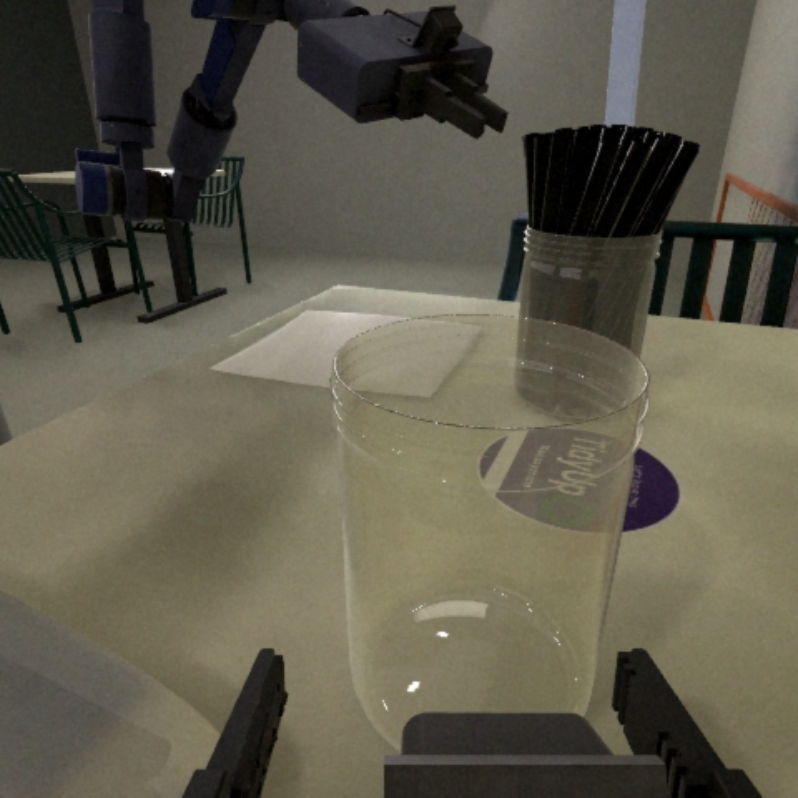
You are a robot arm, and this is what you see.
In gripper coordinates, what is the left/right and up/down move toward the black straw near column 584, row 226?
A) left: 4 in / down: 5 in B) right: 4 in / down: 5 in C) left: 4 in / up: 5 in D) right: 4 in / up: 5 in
D) right: 4 in / up: 5 in
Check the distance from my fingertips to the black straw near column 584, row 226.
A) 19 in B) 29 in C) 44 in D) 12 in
D) 12 in
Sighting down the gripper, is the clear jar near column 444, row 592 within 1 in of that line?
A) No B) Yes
B) Yes
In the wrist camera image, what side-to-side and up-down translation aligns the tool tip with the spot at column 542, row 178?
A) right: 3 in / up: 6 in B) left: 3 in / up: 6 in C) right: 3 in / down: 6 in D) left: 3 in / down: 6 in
A) right: 3 in / up: 6 in
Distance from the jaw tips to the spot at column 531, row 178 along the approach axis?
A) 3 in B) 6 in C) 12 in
C) 12 in
